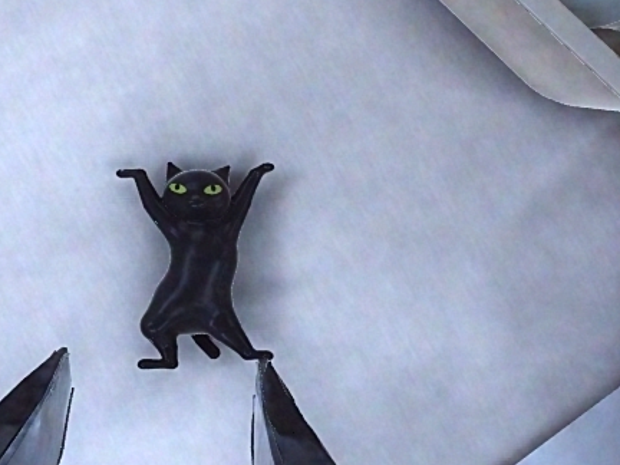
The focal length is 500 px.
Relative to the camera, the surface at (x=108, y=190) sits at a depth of 13.9 cm.
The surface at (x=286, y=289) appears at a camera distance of 15.0 cm.
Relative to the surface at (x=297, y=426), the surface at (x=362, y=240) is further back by 6.6 cm.
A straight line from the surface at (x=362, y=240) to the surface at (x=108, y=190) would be 7.6 cm long.
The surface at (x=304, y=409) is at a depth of 15.3 cm.
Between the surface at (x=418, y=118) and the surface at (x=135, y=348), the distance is 10.7 cm.
